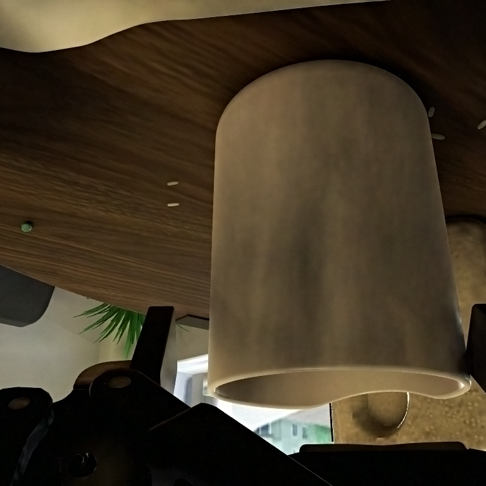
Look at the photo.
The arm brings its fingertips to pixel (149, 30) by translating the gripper 5 centimeters to the left, 8 centimeters up and 3 centimeters forward.
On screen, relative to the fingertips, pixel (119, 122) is higher.
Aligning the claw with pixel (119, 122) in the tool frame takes 7 centimeters to the left and 5 centimeters up.
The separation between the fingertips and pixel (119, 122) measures 11 centimeters.
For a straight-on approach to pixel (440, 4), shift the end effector 4 centimeters to the right and 9 centimeters up.
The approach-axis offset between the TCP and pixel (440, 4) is 2 centimeters.
